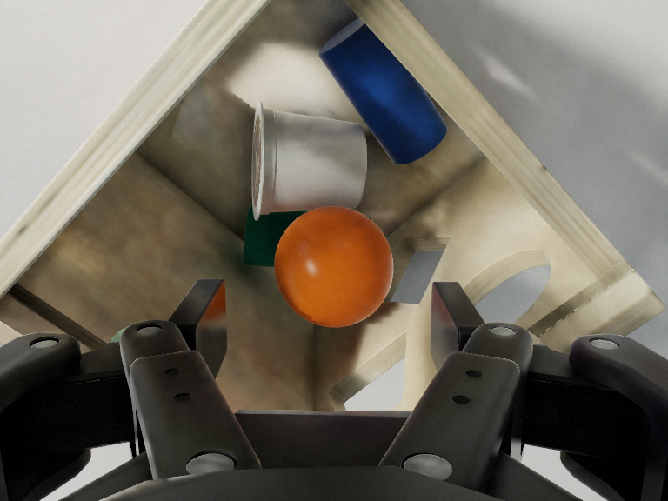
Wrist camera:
In the wrist camera frame, the gripper points at the spot at pixel 512,90 by going up.
With respect to the fingers, the spot at pixel 512,90 is located on the right.
Seen from the gripper's frame, the fingertips reach the spot at pixel 344,337 by moving 0.3 in to the right, 1.8 in down and 3.6 in forward.
In its own frame, the gripper should go toward the orange toy by 0.0 in to the left and 0.1 in up.
From the end effector fingertips to the spot at pixel 351,360 it is 3.4 in.
In the gripper's forward direction, the gap from the tips to the orange toy measures 2.4 in.
